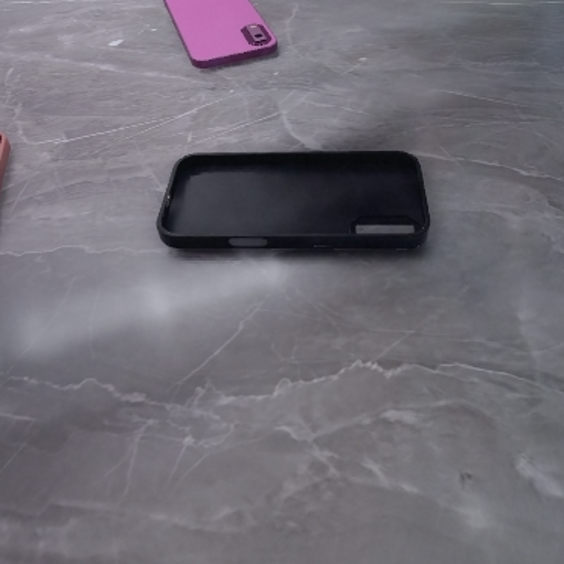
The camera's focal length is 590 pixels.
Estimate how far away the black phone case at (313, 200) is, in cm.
34.8
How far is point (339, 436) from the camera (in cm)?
24.3
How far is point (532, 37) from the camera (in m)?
0.470
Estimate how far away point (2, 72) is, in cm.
48.1
